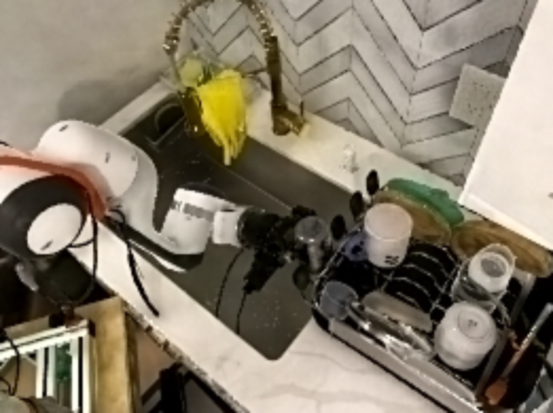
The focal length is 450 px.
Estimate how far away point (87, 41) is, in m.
1.07
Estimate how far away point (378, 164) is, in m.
1.07
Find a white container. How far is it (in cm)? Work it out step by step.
Location: (382, 234)
Endpoints: (372, 262), (387, 203)
Size in pixels = √((387 - 372)² + (262 - 203)²) = 61 px
True size ≈ 11.3 cm
Depth = focal length × true size / size in pixels = 450 × 11.3 / 61 = 83.4 cm
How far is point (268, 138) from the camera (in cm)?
114.2
